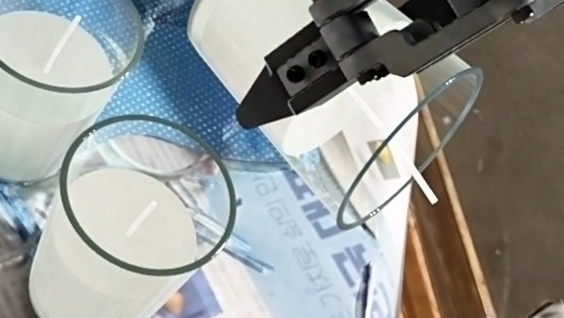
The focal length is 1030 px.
To pick up the glass candle near (136,206), how wide is it across, in m? No need to be exact. Reply in plain English.
It measures about 0.07 meters.
I'd like the distance from the camera to the glass candle near (136,206). Measure in m. No need to be exact. Reply in plain English.
The camera is 0.42 meters from the glass candle near (136,206).
Roughly how long would you say the glass candle near (136,206) is, in m? No need to be exact. Reply in plain English.
It's 0.10 meters long.
